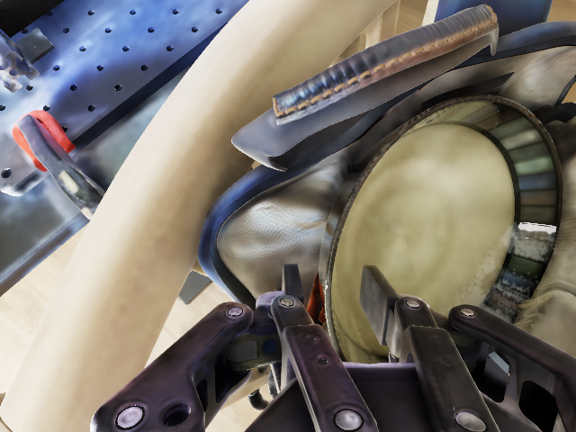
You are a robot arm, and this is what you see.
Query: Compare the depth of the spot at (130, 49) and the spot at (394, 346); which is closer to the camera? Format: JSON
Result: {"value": "spot at (394, 346)"}
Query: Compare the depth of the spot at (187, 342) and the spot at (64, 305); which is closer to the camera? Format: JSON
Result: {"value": "spot at (187, 342)"}
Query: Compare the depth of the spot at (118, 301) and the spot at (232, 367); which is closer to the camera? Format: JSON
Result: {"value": "spot at (232, 367)"}
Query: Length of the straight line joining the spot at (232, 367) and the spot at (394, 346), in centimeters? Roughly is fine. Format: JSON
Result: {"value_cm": 6}
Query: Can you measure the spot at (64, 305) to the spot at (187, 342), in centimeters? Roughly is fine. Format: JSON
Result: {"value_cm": 7}
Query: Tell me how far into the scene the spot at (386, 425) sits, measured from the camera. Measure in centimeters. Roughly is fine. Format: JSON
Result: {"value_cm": 7}
